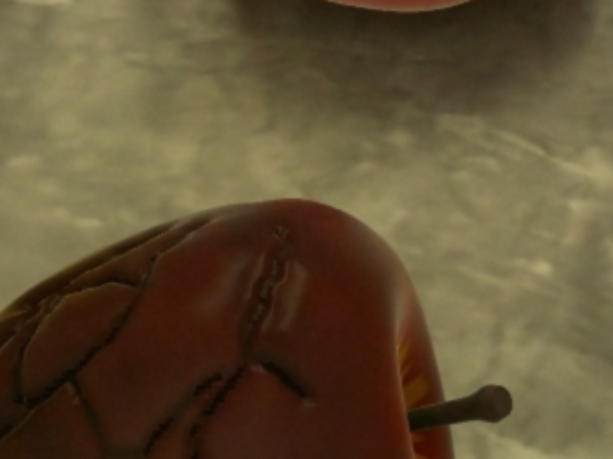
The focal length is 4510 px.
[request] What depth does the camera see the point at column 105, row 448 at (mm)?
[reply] 552 millimetres
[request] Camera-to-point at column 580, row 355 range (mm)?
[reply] 644 millimetres
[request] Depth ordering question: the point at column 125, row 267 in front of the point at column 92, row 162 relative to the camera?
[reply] yes
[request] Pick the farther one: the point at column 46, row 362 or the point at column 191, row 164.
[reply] the point at column 191, row 164
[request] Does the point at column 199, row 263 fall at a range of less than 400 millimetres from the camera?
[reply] no
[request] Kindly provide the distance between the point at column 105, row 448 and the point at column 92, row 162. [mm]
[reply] 136 millimetres
